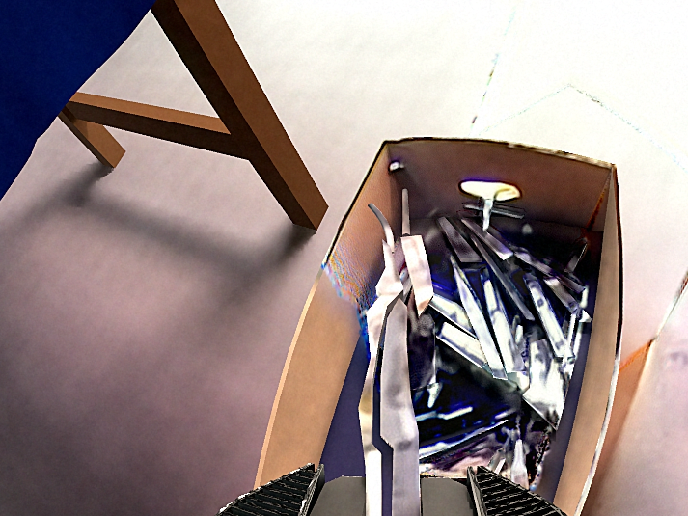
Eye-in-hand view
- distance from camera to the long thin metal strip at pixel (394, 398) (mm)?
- About 157 mm.
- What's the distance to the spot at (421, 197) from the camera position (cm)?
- It's about 66.6 cm away.
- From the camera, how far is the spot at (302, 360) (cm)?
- It's 54.6 cm away.
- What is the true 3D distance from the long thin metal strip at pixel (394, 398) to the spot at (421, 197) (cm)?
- Approximately 53.0 cm.
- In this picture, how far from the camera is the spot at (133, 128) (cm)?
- I'd estimate 81.6 cm.
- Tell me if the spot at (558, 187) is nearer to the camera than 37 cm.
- no
